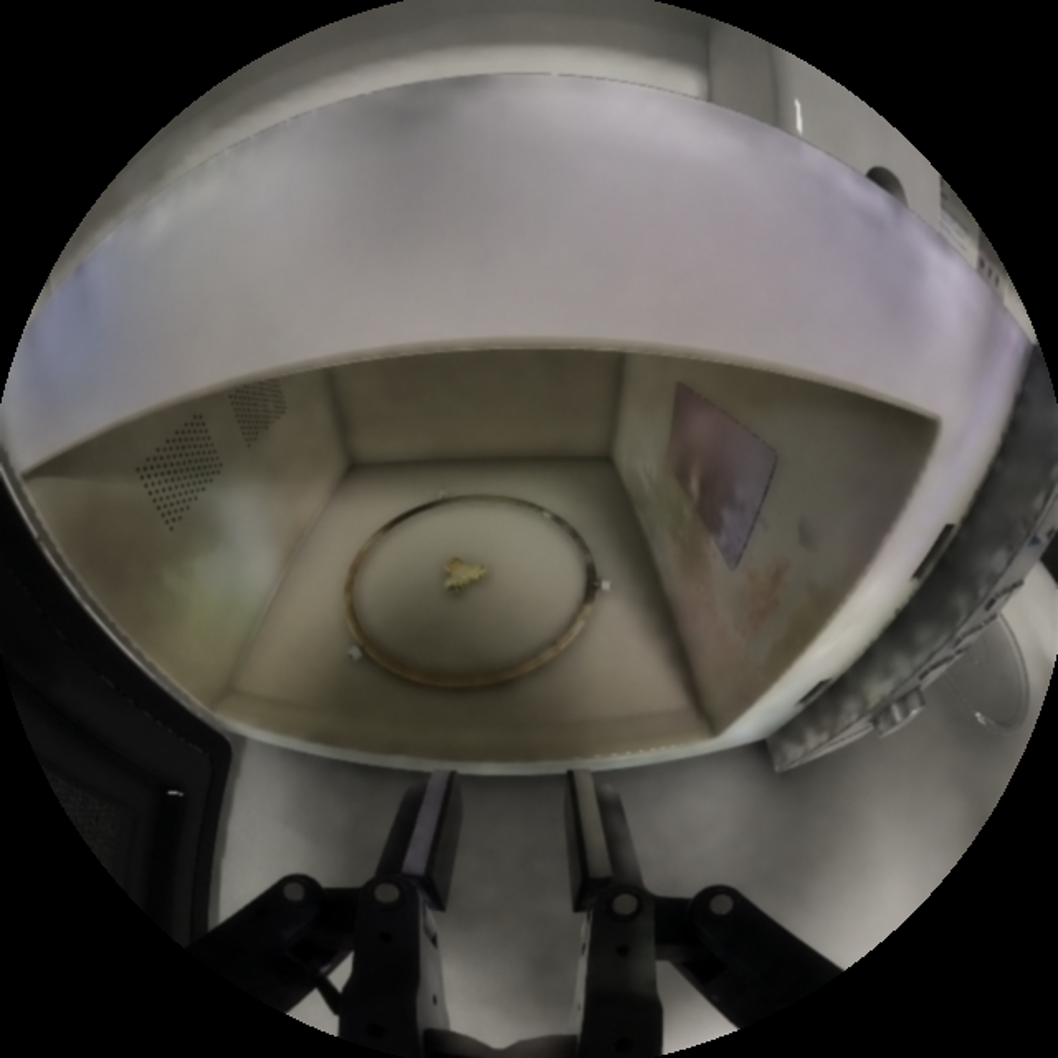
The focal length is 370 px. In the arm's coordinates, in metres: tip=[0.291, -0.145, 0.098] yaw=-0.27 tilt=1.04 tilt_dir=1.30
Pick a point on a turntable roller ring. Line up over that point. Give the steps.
Turntable roller ring: at (433, 678)
Where the gripper would land: (521, 823)
Offset right in the picture ≈ -0.047 m
Offset up in the picture ≈ 0.071 m
Picture right, in the arm's axes = (cos(yaw), sin(yaw)) = (cos(-0.27), sin(-0.27)) = (0.964, -0.267)
Picture up, in the arm's axes = (-sin(yaw), cos(yaw)) = (0.267, 0.964)
Move = offset right · picture right + offset up · picture up = -0.047 · (0.964, -0.267) + 0.071 · (0.267, 0.964) = (-0.026, 0.081) m
Target = tip + move = (0.291, -0.145) + (-0.026, 0.081) = (0.265, -0.064) m
Distance to move = √((-0.026)² + 0.081²) = 0.085 m
Lined up before moving (within 0.02 m)? 0.085 ≥ 0.02, so no
